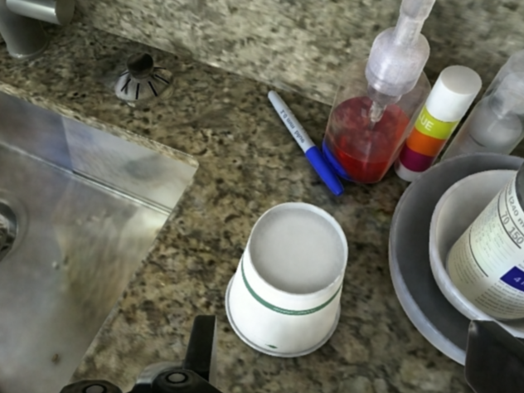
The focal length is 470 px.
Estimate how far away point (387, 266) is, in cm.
39.4
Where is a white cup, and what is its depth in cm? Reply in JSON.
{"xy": [293, 321], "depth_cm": 30.8}
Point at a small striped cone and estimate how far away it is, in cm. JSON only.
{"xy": [153, 77], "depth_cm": 48.1}
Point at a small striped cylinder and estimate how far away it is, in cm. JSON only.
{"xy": [408, 164], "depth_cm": 41.4}
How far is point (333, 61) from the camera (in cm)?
42.9
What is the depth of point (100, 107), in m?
0.486
